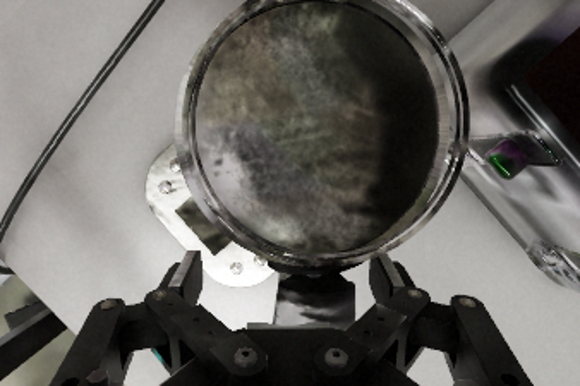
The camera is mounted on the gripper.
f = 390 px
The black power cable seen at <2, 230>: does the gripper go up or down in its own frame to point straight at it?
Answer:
down
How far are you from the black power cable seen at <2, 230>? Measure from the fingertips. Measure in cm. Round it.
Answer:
32
